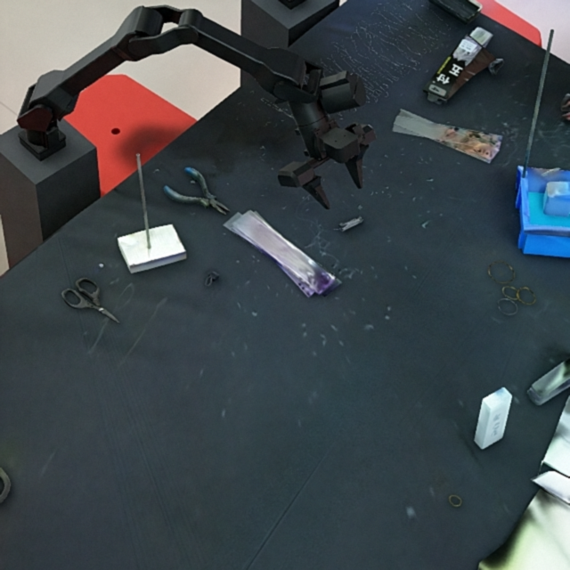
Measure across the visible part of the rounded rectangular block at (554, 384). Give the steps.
Real span ~ 3.9 cm
Endpoints: (546, 374), (560, 392)
Span in pixels = sqrt((560 - 546)**2 + (392 - 374)**2) = 23 px
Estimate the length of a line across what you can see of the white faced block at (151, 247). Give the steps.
Real span ~ 10.3 cm
Endpoints: (123, 256), (179, 240)
Span in pixels = sqrt((179 - 123)**2 + (256 - 240)**2) = 58 px
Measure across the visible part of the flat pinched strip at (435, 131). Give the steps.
Real span ~ 19.8 cm
Endpoints: (397, 116), (494, 156)
Span in pixels = sqrt((494 - 397)**2 + (156 - 116)**2) = 105 px
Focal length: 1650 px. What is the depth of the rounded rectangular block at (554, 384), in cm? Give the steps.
Distance = focal length * real span / span in pixels = 1650 * 3.9 / 23 = 279.8 cm
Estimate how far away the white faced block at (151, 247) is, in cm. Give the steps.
Distance = focal length * real span / span in pixels = 1650 * 10.3 / 58 = 293.0 cm
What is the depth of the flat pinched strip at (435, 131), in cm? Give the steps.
Distance = focal length * real span / span in pixels = 1650 * 19.8 / 105 = 311.1 cm
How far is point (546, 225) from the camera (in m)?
2.83
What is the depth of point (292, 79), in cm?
275.0
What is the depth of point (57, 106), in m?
2.89
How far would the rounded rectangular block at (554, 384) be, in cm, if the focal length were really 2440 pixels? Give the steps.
Distance = focal length * real span / span in pixels = 2440 * 3.9 / 23 = 413.7 cm
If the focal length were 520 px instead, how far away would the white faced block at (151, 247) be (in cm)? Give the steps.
Distance = focal length * real span / span in pixels = 520 * 10.3 / 58 = 92.3 cm
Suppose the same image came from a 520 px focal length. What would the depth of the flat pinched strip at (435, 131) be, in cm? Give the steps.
Distance = focal length * real span / span in pixels = 520 * 19.8 / 105 = 98.1 cm
